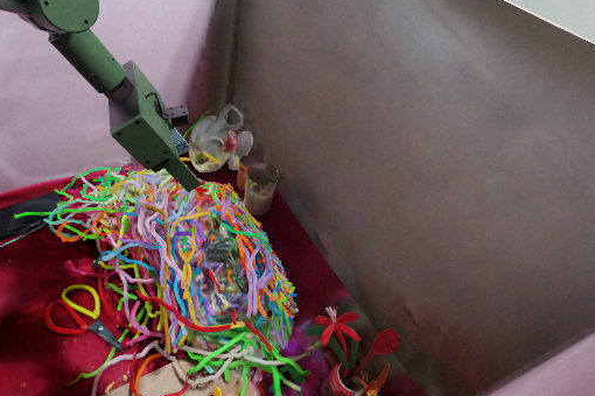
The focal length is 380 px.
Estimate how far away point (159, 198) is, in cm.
74.6
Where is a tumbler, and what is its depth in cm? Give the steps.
Position in the image: (263, 193)
Edges: (258, 215), (263, 162)
Size in pixels = √((263 - 258)² + (215 - 162)²) = 53 px
Actual size ≈ 12.4 cm
Distance from the camera = focal length × actual size / size in pixels = 380 × 12.4 / 53 = 88.9 cm
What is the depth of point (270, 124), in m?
0.89
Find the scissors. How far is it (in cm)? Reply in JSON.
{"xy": [99, 327], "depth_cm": 66.2}
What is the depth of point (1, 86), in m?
0.68
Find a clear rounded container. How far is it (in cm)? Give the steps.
Position in the image: (208, 135)
Edges: (199, 171), (226, 104)
Size in pixels = √((226 - 199)² + (171 - 104)²) = 72 px
Actual size ≈ 17.5 cm
Distance from the camera = focal length × actual size / size in pixels = 380 × 17.5 / 72 = 92.4 cm
